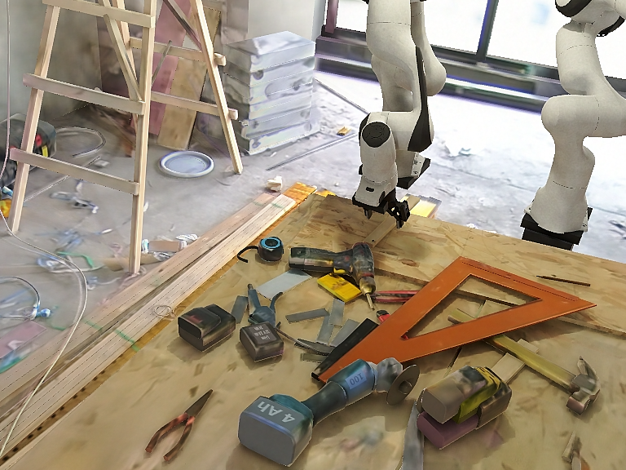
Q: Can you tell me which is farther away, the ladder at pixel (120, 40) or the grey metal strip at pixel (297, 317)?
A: the ladder
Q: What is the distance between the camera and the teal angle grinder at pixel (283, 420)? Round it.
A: 1.3 m
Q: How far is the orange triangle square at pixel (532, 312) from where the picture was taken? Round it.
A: 1.7 m
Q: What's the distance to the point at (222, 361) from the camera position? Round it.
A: 1.5 m
